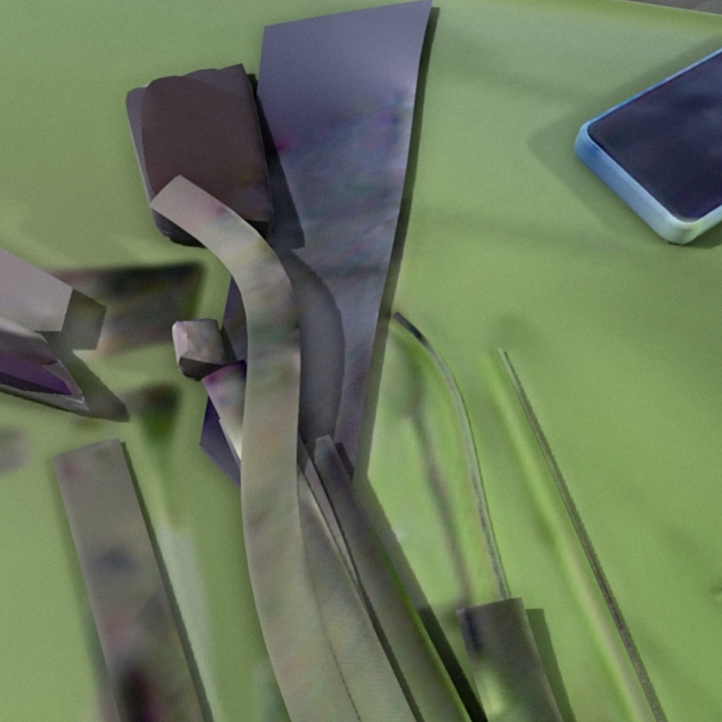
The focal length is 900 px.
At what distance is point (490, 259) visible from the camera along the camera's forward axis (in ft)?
1.300

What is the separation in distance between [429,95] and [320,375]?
0.561 ft

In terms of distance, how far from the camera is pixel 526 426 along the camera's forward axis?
35.7cm

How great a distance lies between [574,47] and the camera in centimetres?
46.9

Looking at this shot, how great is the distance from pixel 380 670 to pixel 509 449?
102 millimetres

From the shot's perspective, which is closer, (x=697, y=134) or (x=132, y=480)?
(x=132, y=480)

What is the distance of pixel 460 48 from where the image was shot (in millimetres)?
461

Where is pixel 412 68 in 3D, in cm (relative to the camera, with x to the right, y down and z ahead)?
(2.6, -14.6, 44.4)

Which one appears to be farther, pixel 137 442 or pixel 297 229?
pixel 297 229

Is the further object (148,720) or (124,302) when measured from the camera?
(124,302)

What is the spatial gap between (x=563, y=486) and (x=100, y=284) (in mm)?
204

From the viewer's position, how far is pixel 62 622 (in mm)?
306

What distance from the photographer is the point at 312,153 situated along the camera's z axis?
411 millimetres

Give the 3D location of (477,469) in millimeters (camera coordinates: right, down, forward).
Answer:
(45, 41, 344)

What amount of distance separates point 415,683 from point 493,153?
0.813 feet

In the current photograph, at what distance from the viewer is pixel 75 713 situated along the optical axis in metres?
0.292

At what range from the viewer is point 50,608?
30.8 cm
